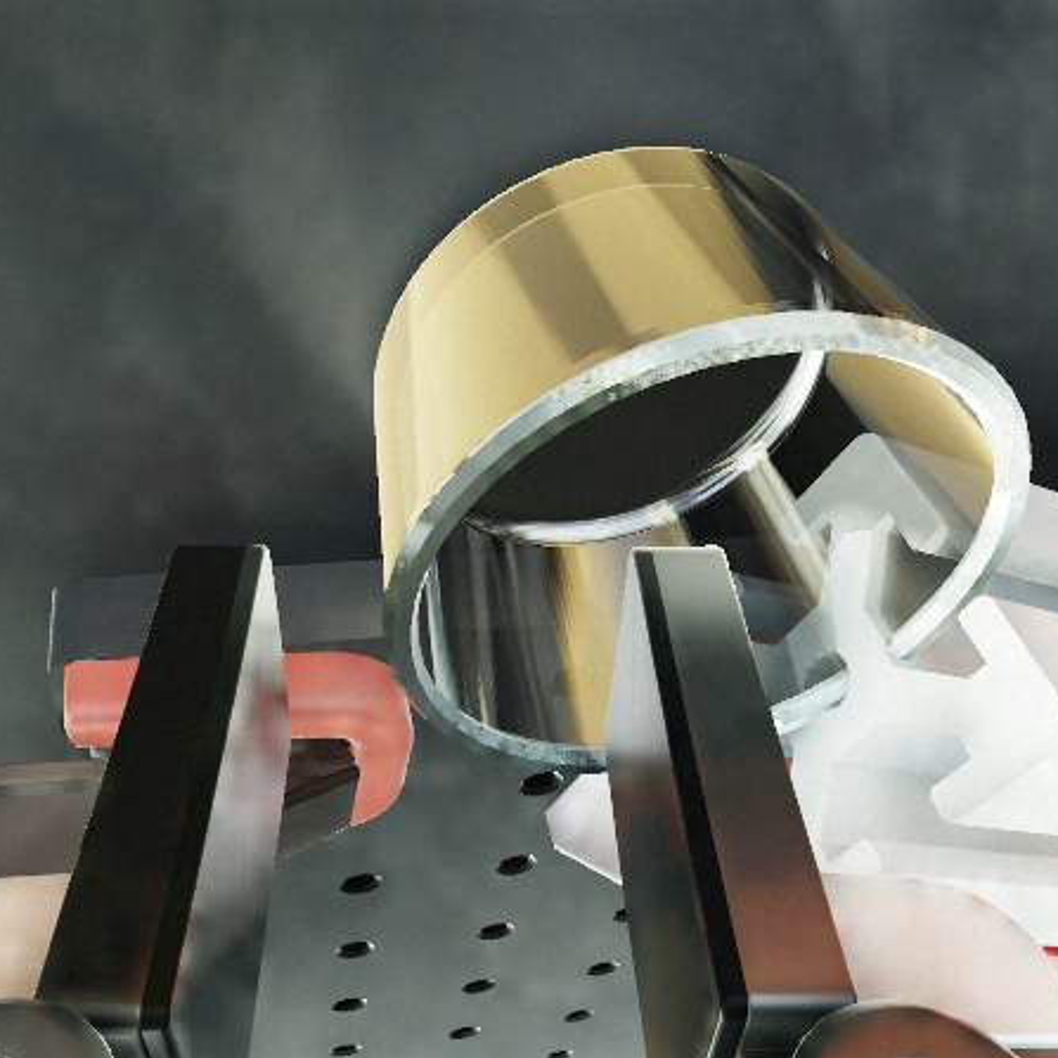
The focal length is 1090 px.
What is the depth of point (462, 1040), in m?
0.236
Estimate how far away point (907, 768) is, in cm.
11.6
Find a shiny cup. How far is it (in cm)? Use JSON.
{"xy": [609, 377], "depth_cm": 7.6}
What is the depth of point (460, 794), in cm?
15.8
